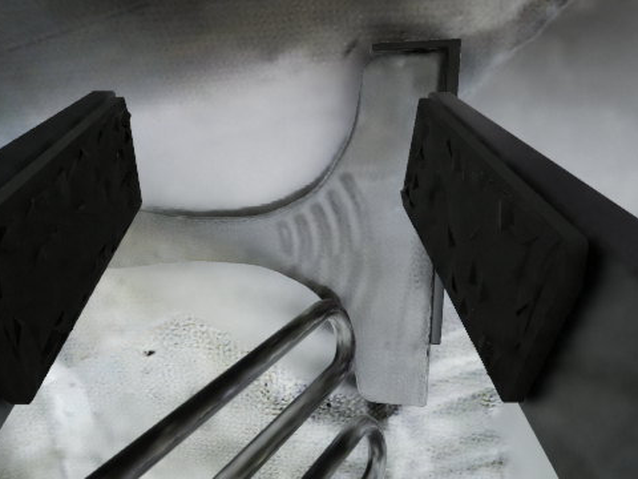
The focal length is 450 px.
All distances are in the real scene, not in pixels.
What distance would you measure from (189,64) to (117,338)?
0.124 m

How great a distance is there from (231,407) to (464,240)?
0.574 feet

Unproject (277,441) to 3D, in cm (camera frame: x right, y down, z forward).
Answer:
(-1.3, 6.4, 14.3)

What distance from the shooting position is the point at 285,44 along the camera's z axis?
16.2 centimetres

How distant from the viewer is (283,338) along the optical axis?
150 millimetres

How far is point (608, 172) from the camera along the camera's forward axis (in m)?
0.180

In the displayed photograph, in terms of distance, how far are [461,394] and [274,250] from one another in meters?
0.105

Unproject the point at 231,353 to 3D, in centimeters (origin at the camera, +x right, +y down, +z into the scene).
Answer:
(-4.0, 5.1, 20.2)

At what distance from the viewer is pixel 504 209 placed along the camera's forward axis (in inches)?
2.09

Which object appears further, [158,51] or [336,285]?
[336,285]

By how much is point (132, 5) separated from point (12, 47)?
0.044m

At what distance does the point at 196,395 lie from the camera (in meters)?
0.123

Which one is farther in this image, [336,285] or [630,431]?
[336,285]

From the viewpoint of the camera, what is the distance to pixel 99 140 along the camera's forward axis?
68mm

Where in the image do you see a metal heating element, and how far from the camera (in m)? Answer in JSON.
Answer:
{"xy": [126, 463], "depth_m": 0.102}

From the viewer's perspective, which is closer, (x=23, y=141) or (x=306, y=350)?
(x=23, y=141)

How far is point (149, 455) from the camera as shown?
0.106 m

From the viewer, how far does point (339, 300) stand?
0.180 meters
